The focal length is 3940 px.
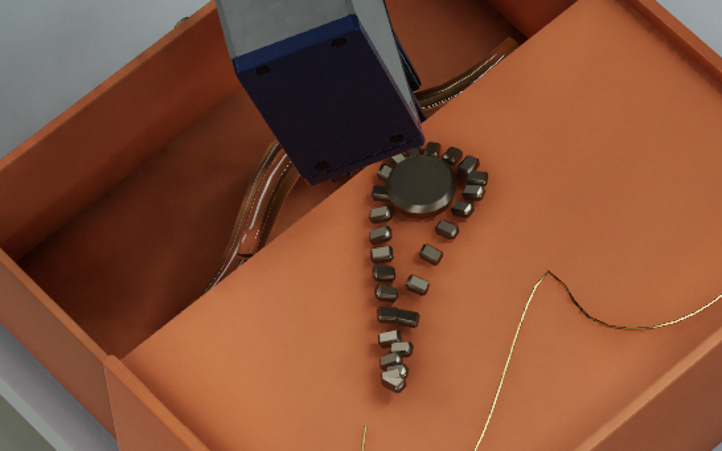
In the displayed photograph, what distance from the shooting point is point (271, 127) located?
1313 mm

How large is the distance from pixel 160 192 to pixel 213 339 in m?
0.125

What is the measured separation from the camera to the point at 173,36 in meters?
1.455

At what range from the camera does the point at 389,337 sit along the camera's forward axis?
4.500ft

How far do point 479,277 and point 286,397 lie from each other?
0.271ft

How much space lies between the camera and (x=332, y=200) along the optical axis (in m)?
1.411

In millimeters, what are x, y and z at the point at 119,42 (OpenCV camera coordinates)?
(-94, -71, 1540)

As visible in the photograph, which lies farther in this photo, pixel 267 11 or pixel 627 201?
pixel 627 201

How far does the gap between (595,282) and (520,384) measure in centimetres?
4.9

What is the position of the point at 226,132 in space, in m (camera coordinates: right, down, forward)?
(-0.051, -0.035, 1.507)

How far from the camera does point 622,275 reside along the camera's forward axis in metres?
1.392

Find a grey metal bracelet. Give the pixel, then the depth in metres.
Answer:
[430,180], 1.405 metres

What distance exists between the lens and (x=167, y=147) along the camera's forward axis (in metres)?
1.505

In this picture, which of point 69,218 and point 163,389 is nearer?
point 163,389

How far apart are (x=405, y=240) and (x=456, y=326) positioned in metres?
0.040

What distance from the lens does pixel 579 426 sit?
1.361m

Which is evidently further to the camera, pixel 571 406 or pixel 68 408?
pixel 68 408

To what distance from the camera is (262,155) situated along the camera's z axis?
4.927 ft
